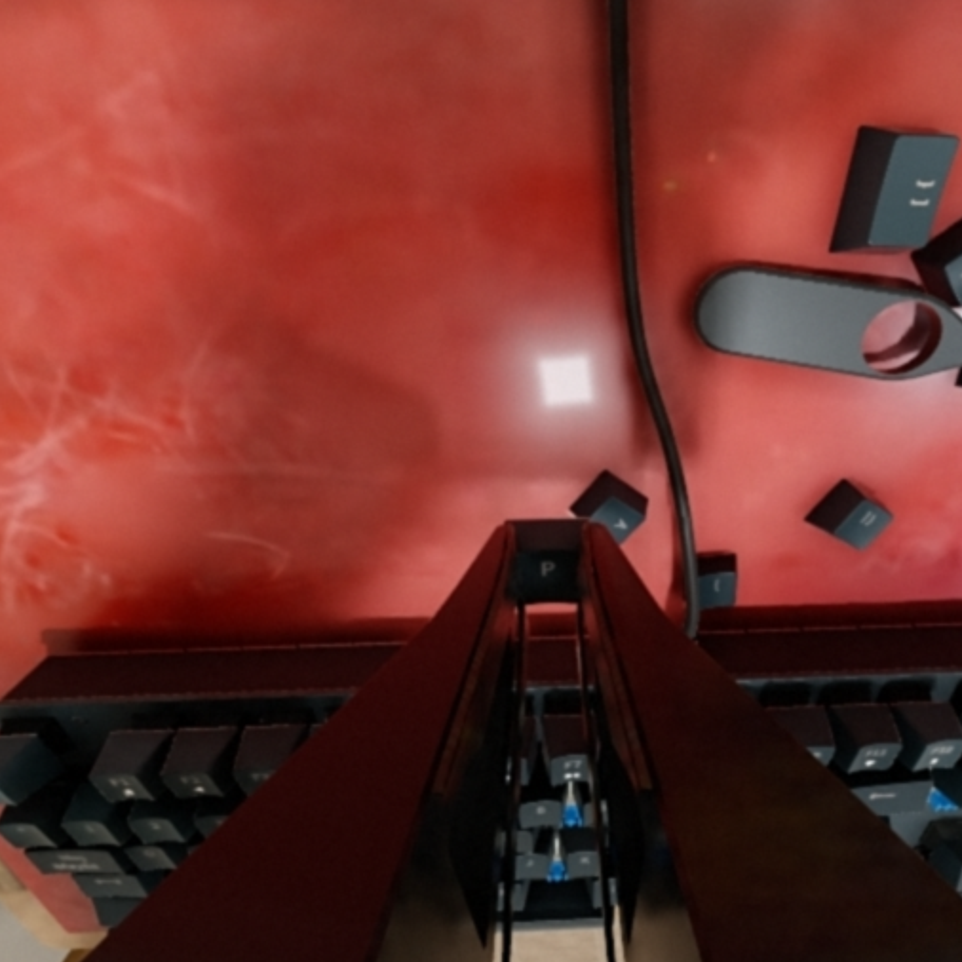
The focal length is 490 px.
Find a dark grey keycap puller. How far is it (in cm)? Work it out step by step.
Position in the image: (780, 326)
Edges: (925, 376), (938, 298)
Size in pixels = √((938 − 925)² + (376 − 298)²) = 79 px
Real size ≈ 1.9 cm
Distance from the camera = focal length × real size / size in pixels = 490 × 1.9 / 79 = 11.8 cm
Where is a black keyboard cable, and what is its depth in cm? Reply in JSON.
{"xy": [618, 31], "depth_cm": 10.0}
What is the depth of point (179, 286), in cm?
12.4
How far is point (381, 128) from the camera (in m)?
0.11
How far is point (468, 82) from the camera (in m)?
0.11
